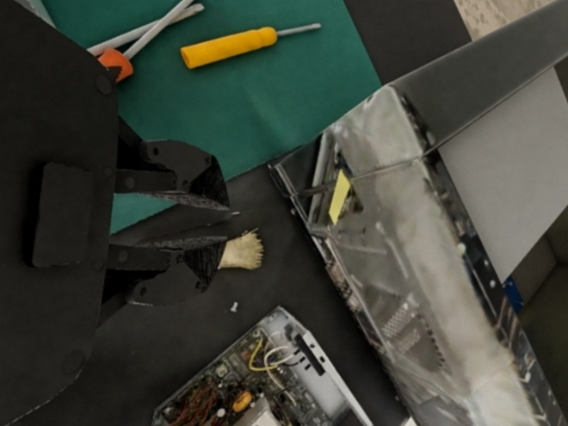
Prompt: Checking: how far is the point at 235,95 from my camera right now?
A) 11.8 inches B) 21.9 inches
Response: A

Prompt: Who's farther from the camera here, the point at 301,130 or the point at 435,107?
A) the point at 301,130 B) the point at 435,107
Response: A

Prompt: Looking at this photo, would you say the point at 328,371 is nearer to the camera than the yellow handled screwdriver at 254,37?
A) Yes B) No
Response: A

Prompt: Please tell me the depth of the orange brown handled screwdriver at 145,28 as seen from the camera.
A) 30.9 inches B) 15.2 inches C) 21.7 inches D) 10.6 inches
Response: D

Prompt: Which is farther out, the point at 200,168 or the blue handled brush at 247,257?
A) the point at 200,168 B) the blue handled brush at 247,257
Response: B

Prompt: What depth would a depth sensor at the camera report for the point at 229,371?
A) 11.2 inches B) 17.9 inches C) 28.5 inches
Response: A

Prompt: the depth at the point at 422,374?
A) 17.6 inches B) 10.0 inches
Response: B

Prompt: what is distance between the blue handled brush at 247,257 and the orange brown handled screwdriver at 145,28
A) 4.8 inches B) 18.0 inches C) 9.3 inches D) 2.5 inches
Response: C

